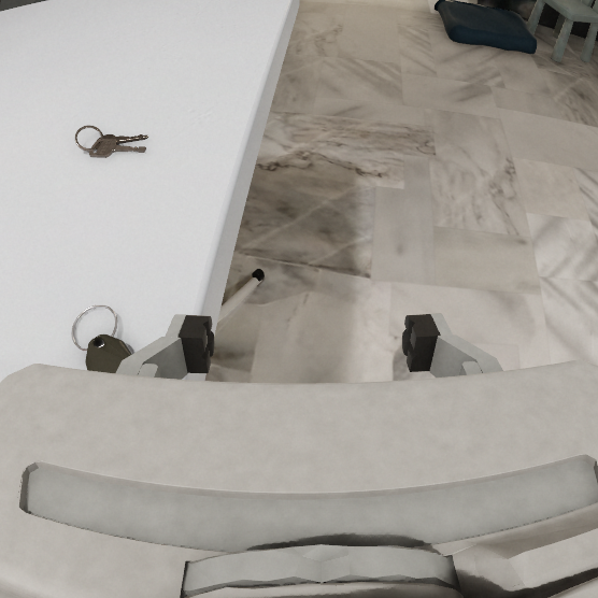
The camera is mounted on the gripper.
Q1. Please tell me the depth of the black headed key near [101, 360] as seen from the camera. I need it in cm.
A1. 21.3 centimetres

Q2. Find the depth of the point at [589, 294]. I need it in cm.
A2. 104.9 centimetres

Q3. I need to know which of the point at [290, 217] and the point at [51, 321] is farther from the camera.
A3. the point at [290, 217]

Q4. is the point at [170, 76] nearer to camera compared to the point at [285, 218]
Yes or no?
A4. yes

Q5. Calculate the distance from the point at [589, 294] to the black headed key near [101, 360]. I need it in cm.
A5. 127.4 centimetres

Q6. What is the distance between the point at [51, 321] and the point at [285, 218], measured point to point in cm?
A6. 100.4 centimetres

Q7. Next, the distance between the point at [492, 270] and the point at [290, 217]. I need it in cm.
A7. 59.6 centimetres

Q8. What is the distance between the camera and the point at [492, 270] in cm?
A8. 110.2 centimetres

